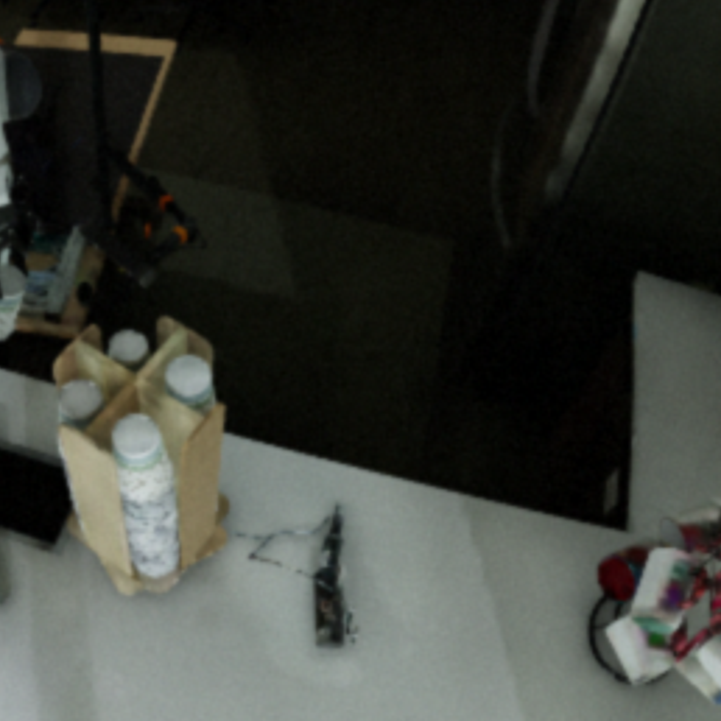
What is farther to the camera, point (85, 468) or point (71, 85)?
point (71, 85)

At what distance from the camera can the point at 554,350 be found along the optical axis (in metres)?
2.512

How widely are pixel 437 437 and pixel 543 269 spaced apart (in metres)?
0.709

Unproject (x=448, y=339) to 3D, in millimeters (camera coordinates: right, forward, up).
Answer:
(319, 2923, 75)

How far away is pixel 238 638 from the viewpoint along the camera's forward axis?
4.318ft

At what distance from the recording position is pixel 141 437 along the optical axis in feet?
3.266

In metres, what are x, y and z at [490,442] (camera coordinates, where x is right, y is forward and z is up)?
(0.439, 2.695, -0.276)

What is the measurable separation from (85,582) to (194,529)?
0.248 metres

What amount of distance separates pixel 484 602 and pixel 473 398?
1.398 meters

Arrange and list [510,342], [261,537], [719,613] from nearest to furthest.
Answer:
[719,613] < [261,537] < [510,342]

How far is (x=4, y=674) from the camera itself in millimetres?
1189

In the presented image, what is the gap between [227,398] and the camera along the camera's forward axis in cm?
260.7

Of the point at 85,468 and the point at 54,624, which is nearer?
the point at 85,468

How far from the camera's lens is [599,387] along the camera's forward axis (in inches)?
90.36

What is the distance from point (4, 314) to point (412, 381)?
1791 mm

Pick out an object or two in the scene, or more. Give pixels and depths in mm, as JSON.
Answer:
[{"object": "mug tree", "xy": [714, 658], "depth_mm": 1165}, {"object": "gadget", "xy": [325, 610], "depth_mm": 1316}, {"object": "wooden cup holder", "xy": [102, 501], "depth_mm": 1107}]

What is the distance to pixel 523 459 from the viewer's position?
267.9 centimetres

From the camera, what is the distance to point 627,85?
1736 mm
